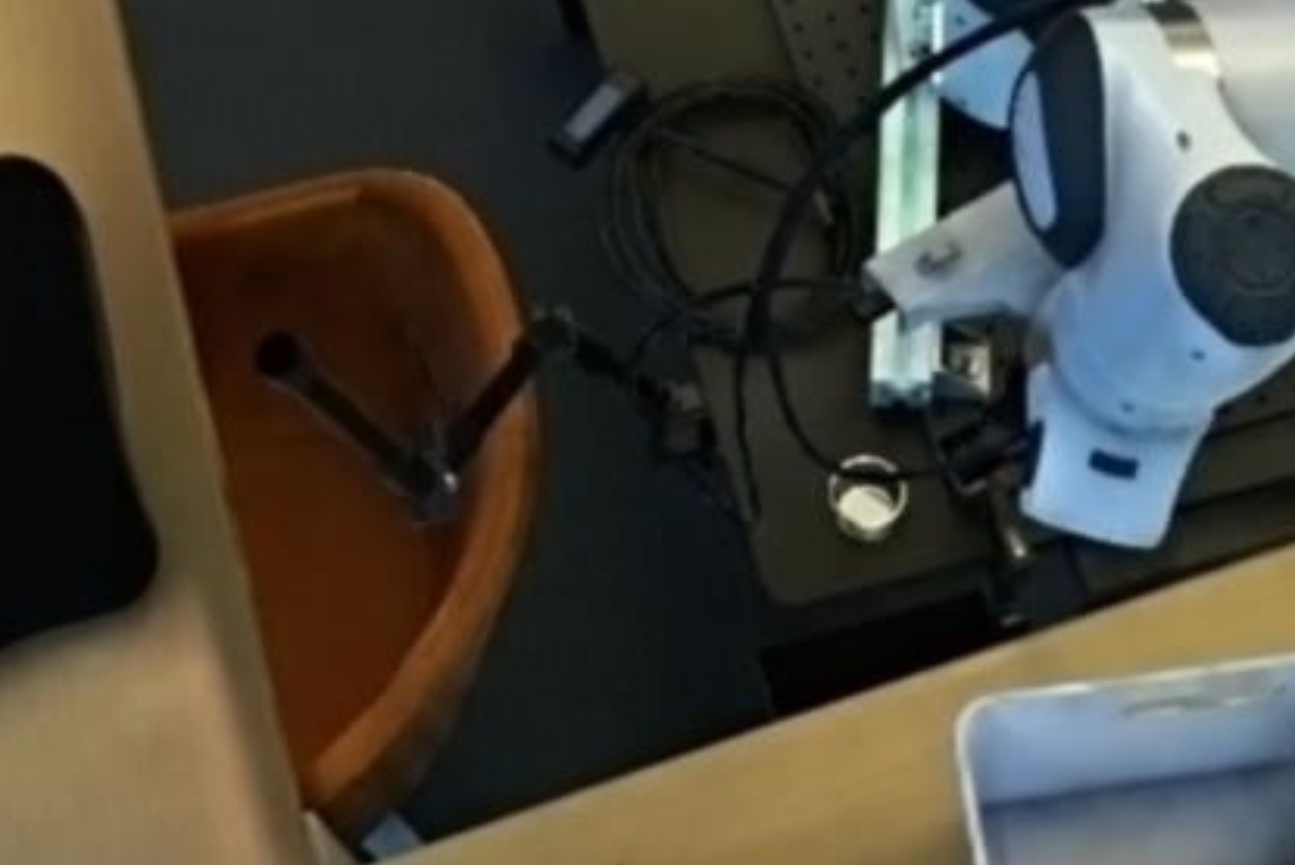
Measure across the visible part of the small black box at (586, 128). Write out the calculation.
Real span ≈ 8.7 cm
Opposite edges: (558, 159), (636, 75)
Span in pixels = √((636 - 558)² + (159 - 75)²) = 115 px
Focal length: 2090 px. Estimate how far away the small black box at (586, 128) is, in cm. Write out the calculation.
Depth = focal length · real span / span in pixels = 2090 · 8.7 / 115 = 158.1 cm
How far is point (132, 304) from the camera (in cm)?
155.9
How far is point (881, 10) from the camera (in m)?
1.555
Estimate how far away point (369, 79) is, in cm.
255.4
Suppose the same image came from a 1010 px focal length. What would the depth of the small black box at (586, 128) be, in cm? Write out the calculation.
Depth = focal length · real span / span in pixels = 1010 · 8.7 / 115 = 76.4 cm
